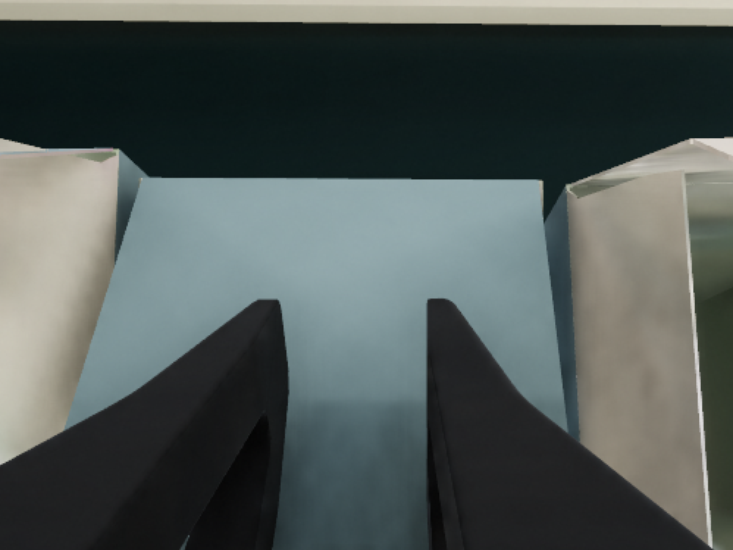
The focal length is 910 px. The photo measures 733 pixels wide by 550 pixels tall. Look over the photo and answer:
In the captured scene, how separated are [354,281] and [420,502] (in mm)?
38

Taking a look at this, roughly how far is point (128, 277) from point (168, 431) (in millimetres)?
72

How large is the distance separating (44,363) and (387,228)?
2.19 inches

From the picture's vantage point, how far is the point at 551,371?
12.5 cm

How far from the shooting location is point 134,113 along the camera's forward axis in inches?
13.64

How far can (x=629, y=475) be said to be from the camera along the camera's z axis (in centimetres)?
12.8

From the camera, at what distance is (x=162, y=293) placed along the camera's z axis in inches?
5.42

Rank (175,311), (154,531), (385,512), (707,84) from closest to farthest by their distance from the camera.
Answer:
(154,531) < (385,512) < (175,311) < (707,84)

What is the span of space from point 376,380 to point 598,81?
24.6 cm

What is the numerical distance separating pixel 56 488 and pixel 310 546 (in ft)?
0.169

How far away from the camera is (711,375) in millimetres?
283

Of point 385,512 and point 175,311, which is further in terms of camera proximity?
point 175,311

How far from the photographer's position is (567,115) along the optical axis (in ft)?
1.103

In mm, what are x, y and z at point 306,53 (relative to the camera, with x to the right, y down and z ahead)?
(-23, -84, 347)

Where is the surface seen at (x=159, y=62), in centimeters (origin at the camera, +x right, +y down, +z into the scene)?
(-7.8, -8.0, 34.9)

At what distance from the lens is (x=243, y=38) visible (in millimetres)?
349

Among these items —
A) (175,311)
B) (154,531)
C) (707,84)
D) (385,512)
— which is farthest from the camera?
(707,84)

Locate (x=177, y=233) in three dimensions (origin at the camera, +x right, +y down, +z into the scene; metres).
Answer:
(-0.030, -0.007, 0.146)

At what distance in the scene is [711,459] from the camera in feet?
0.934

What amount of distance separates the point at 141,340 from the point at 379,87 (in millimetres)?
229

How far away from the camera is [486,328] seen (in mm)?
130

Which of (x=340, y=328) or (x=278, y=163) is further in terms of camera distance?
(x=278, y=163)

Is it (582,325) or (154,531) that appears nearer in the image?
(154,531)
